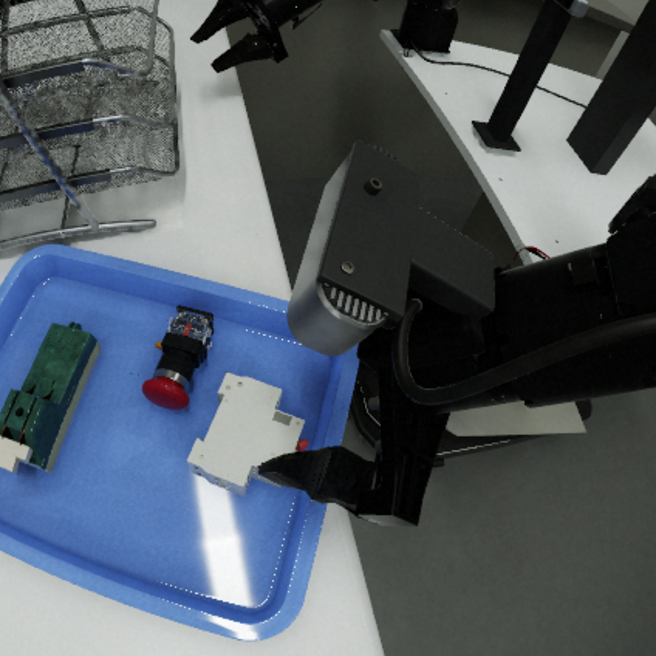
The white circuit breaker located at column 248, row 416 — depth in cm? 31.8cm
The silver mesh rack located at column 5, row 98 — depth in cm? 26.4cm
The spot at column 95, row 495 — depth in cm? 30.2cm
The spot at column 166, row 231 — depth in cm? 44.1cm
